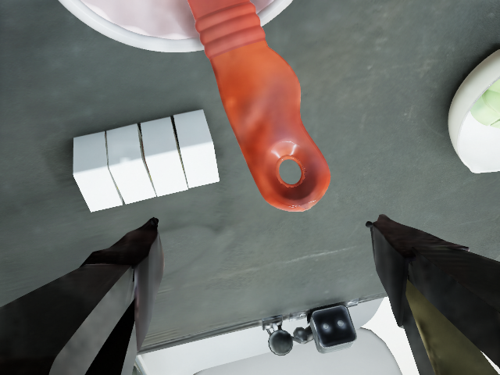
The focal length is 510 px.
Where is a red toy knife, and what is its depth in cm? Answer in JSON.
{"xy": [262, 98], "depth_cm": 18.0}
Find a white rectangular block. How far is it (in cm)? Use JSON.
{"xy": [202, 155], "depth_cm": 33.0}
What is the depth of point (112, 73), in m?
0.31
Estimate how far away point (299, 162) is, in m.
0.18
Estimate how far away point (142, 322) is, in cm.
12.9
